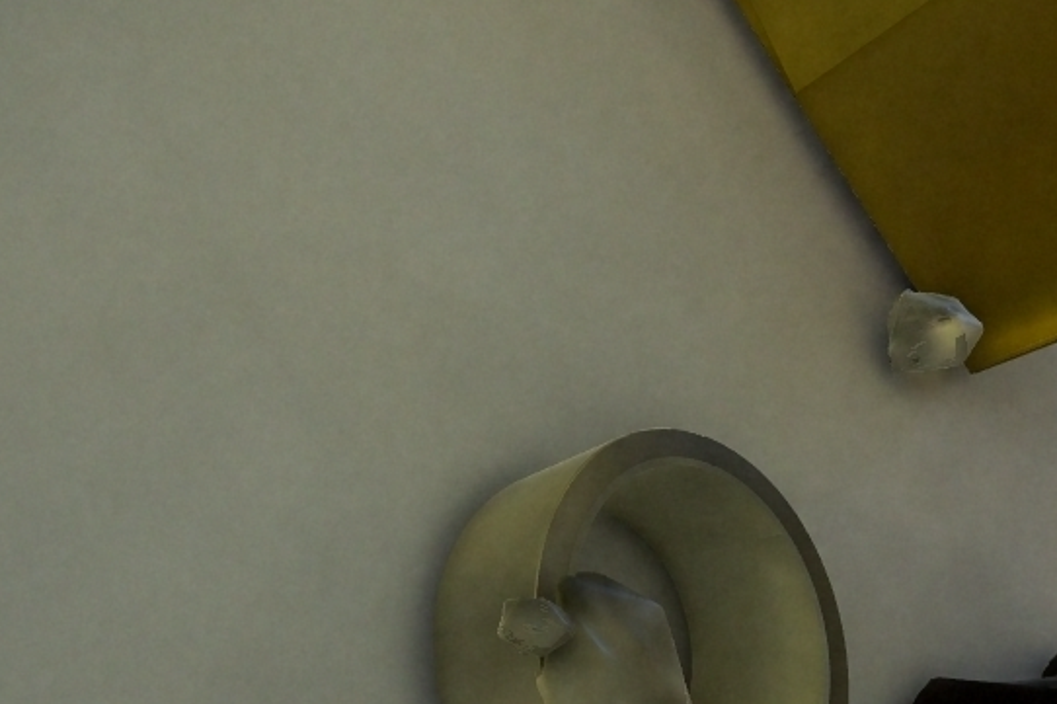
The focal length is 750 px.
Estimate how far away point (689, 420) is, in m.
0.258
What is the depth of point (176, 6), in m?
0.207
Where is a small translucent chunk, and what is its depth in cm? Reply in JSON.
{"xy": [919, 322], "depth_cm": 31.5}
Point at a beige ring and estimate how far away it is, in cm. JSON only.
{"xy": [586, 650], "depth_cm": 14.7}
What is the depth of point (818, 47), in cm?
34.6
